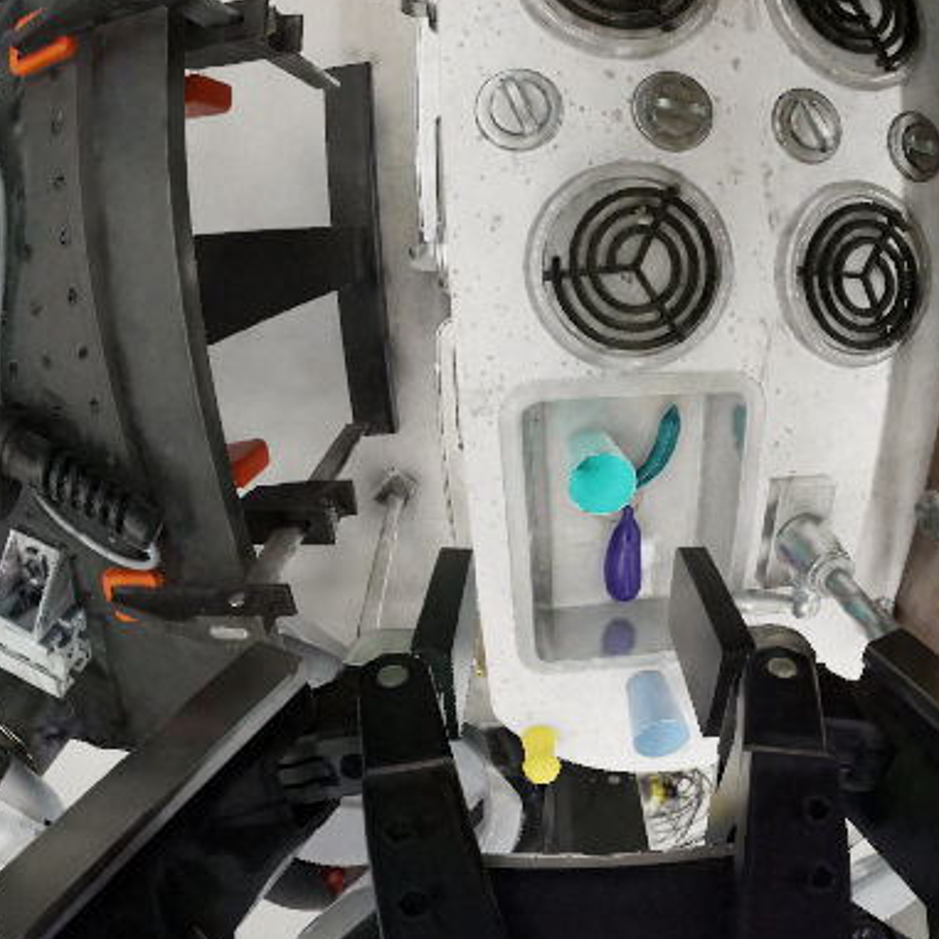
How far forward of the tool tip is the stove knob at x=521, y=109, along the tool axis?
234mm
What's the forward offset of the turquoise cup at x=590, y=469 from the fingertips along the tool axis?
325mm
Shift the hand to face the stove knob at x=521, y=109: how much over and up or down?
Left: 18mm; up: 147mm
From where the fingers are now, what move reaches the purple toy eggplant at x=627, y=582? Give all three directions.
Right: 66mm; down: 205mm; forward: 301mm
Could you tell me how far to the left or right the turquoise cup at x=590, y=469 is from the fingers?
Right: 33mm
